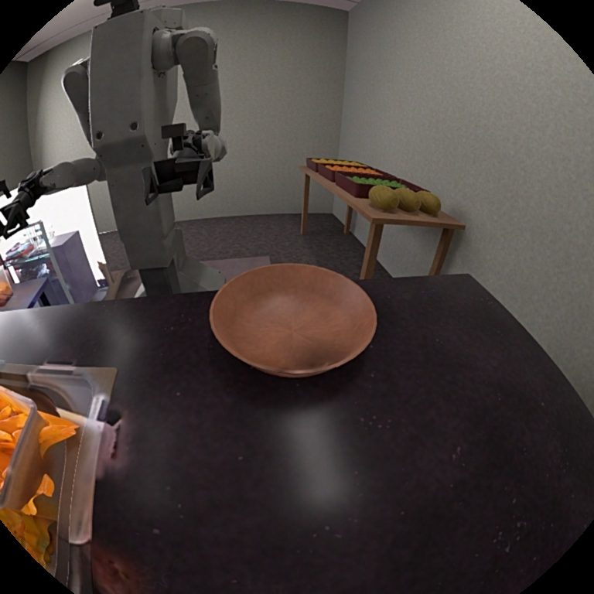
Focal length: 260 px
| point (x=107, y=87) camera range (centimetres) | 39.2 |
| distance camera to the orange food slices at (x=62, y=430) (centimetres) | 15.2 |
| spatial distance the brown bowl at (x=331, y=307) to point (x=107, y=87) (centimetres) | 82.3 |
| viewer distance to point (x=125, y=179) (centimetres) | 62.3 |
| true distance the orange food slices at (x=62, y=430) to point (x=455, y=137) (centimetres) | 185.8 |
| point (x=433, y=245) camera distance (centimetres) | 152.0 |
